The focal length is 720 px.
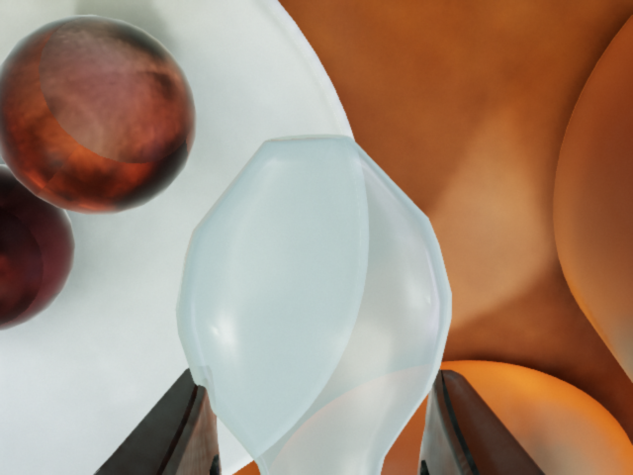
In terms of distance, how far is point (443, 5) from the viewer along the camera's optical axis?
200mm

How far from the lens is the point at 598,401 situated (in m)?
0.263

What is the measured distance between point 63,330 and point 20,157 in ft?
0.277

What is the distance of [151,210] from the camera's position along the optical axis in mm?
215

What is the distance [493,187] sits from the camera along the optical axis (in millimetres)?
224

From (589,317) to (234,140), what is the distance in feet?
0.393

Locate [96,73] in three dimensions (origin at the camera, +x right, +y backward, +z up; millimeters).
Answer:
(-47, -152, 35)

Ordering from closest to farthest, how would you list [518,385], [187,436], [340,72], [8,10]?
[187,436]
[8,10]
[340,72]
[518,385]

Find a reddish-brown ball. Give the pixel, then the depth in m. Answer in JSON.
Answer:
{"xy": [75, 118], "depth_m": 0.151}

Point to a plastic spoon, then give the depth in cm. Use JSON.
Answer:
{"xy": [296, 292], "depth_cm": 8.6}

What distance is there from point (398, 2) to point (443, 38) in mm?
17

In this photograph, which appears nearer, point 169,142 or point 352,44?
point 169,142

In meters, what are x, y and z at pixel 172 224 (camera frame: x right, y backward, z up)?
(-0.043, -0.216, 0.004)

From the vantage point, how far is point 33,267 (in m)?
0.189

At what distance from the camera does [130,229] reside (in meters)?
0.218

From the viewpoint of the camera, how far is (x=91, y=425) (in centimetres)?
21.9

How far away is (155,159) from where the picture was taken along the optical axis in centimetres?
16.2
